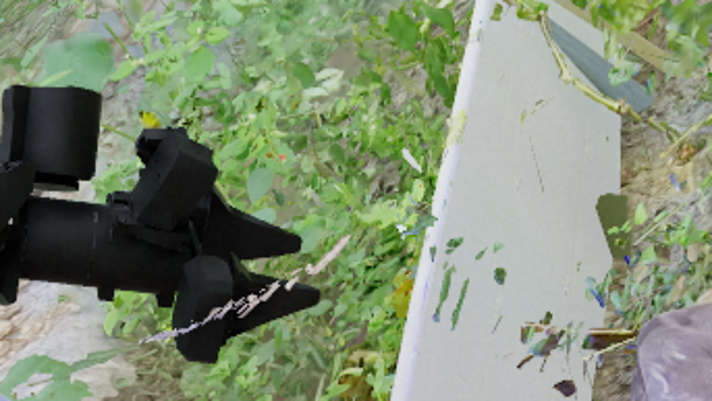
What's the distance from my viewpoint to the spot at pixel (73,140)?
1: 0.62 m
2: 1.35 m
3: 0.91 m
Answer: 2: 1.35 m
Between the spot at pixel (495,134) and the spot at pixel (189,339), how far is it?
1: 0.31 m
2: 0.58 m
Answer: 2: 0.58 m
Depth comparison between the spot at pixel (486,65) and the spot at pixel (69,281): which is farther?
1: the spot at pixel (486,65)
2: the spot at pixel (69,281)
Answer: 1: the spot at pixel (486,65)
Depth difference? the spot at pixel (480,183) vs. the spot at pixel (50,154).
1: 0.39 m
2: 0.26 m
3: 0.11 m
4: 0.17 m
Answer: 1: 0.39 m
